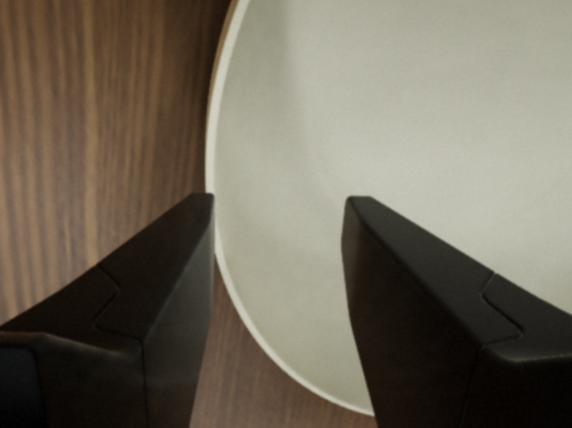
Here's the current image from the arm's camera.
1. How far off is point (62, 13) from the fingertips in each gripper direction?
Left by 5.3 centimeters; up by 2.1 centimeters; forward by 7.3 centimeters.
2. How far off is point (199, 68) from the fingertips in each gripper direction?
Left by 1.9 centimeters; up by 0.4 centimeters; forward by 8.3 centimeters.
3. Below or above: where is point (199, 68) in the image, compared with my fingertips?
Above.
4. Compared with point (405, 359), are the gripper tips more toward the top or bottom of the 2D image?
Top.
